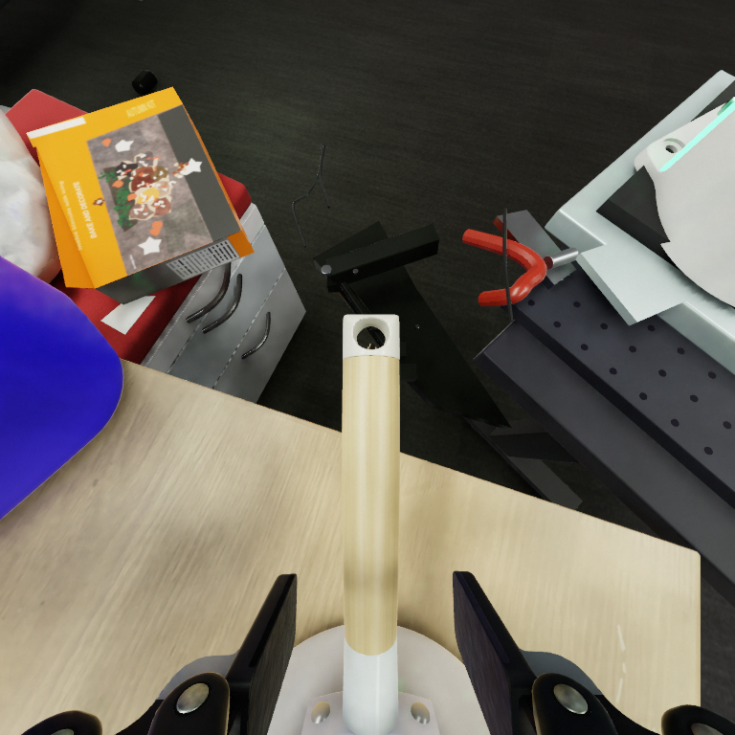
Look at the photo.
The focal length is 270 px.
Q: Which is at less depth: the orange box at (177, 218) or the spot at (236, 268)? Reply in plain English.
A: Of the orange box at (177, 218) and the spot at (236, 268), the shallower in depth is the orange box at (177, 218).
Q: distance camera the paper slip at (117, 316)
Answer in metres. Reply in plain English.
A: The paper slip at (117, 316) sits 0.416 m from the camera.
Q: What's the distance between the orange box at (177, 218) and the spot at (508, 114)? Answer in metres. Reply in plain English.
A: The orange box at (177, 218) and the spot at (508, 114) sit about 1.641 m from each other.
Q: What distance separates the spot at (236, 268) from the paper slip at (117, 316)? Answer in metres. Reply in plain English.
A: The estimated distance from the paper slip at (117, 316) to the spot at (236, 268) is 0.220 m.
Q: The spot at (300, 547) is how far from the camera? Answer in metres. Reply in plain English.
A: The camera's distance to the spot at (300, 547) comes out to 0.168 m.
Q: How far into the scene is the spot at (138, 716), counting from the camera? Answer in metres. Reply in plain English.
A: From the viewpoint of this photo, the spot at (138, 716) is 0.147 m away.
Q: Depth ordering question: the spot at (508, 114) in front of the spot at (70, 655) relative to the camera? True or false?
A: false
